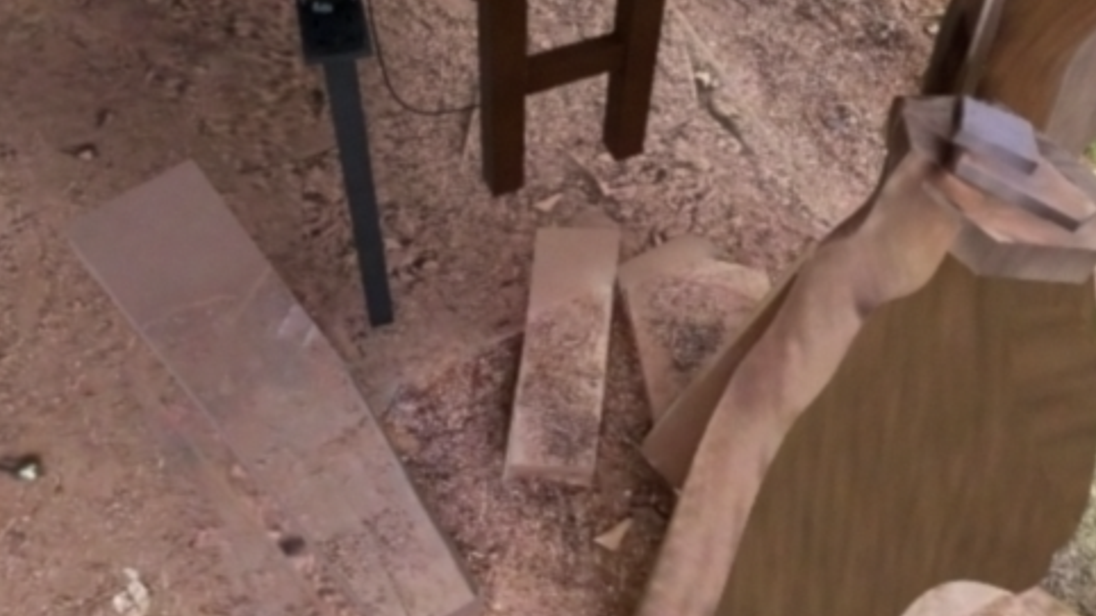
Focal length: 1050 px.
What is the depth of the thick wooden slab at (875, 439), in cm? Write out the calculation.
Actual span: about 49.2 cm
Opposite edges: (736, 370), (1072, 538)
Apparent span = sqrt((1072 - 736)^2 + (538 - 370)^2) = 376 px
Distance = focal length * actual span / apparent span = 1050 * 49.2 / 376 = 137.4 cm
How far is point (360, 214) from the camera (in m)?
1.670
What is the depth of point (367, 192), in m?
1.633
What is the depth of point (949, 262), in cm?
121.8
